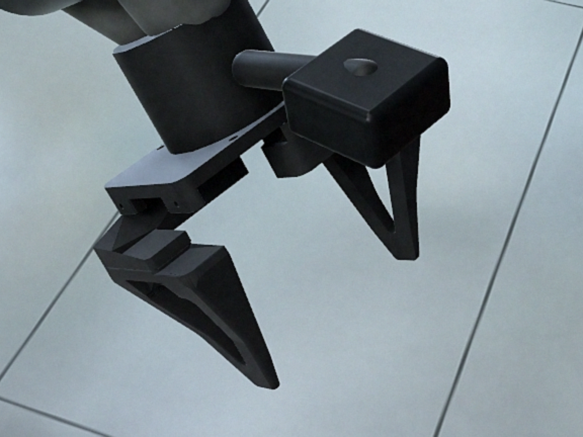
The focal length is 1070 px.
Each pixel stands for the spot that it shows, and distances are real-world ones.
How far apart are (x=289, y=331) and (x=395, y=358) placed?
16.4 centimetres

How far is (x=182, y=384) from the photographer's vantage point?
1542 millimetres

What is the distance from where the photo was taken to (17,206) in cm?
179.5

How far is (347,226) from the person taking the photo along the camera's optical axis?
1740 mm

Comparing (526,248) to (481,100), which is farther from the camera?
(481,100)

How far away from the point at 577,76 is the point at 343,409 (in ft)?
2.785

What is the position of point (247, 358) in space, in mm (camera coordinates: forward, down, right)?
(426, 56, -18)

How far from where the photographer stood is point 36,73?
2032mm

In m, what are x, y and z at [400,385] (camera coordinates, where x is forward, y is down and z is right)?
(1.527, 0.240, 0.156)

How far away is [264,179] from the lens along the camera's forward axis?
71.62 inches

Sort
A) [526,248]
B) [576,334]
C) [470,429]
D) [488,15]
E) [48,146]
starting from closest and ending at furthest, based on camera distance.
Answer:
[470,429] < [576,334] < [526,248] < [48,146] < [488,15]

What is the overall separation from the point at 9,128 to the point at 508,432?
1033 mm

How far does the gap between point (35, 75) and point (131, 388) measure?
0.752 meters

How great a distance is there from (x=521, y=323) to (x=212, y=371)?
0.468 m

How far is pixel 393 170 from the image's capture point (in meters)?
0.455

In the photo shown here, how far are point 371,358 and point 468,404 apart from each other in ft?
0.509

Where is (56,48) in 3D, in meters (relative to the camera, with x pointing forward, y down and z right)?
(2.082, -0.330, -0.455)

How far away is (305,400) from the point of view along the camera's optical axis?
151.6 cm

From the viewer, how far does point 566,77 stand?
1975 mm

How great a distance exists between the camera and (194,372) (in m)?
1.555

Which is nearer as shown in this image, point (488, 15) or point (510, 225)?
point (510, 225)

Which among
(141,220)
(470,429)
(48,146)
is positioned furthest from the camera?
(48,146)
